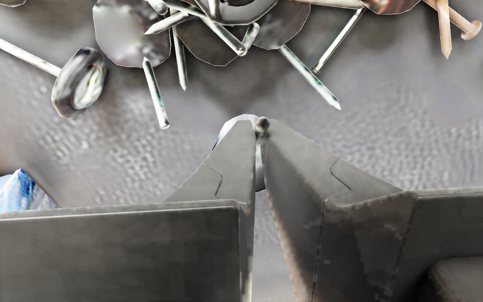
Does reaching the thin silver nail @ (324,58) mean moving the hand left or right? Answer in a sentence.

Relative to the end effector, the thin silver nail @ (324,58) falls on the right.

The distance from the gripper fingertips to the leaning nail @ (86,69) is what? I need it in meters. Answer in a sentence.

Right now, the leaning nail @ (86,69) is 0.067 m from the gripper tips.

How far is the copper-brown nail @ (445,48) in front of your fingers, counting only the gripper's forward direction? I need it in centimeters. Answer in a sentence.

Along where the gripper points, the separation between its tips and the copper-brown nail @ (445,48) is 4.3 cm.

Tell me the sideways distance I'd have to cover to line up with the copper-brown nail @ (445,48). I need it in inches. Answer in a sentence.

The side-to-side move that centers the gripper on the copper-brown nail @ (445,48) is 3.1 in right.

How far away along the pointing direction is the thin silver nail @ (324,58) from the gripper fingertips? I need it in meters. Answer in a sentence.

The forward offset of the thin silver nail @ (324,58) from the gripper's fingertips along the gripper's axis is 0.048 m.

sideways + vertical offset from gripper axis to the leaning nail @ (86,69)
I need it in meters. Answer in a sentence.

To center the leaning nail @ (86,69) on the tool axis, the gripper moves 0.056 m left and 0.011 m up.

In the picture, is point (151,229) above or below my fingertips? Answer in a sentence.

In the picture, point (151,229) is below the fingertips.

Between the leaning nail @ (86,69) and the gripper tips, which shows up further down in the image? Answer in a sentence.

The gripper tips are further down in the image.

